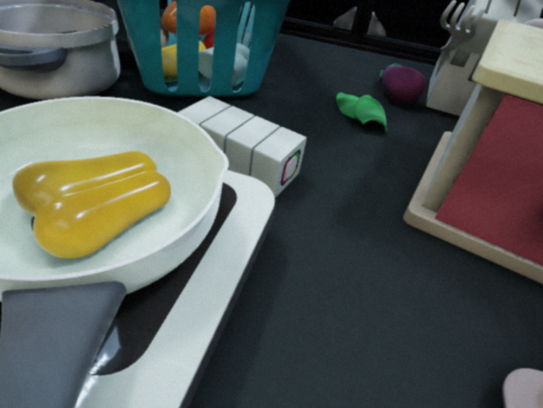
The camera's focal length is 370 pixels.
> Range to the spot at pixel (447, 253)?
about 0.240 metres
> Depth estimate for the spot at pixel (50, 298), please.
about 0.111 metres
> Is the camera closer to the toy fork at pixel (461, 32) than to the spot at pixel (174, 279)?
no
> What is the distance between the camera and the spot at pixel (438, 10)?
about 0.513 metres
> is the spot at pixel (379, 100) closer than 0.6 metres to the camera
yes
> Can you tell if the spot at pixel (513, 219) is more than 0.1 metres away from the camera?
yes
